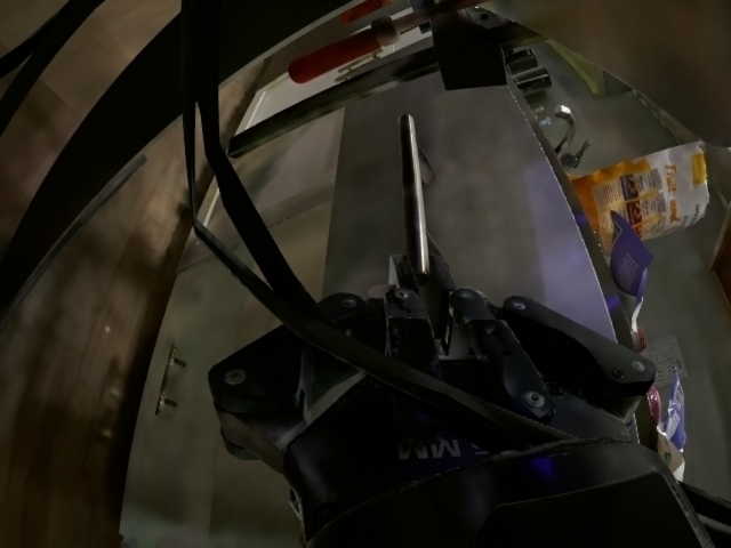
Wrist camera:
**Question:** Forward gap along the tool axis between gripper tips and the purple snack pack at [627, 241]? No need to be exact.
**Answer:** Approximately 10 cm.

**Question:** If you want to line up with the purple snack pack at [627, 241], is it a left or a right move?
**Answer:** Right.

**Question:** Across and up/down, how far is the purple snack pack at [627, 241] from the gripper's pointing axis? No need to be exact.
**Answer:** 22 cm to the right; 2 cm down.

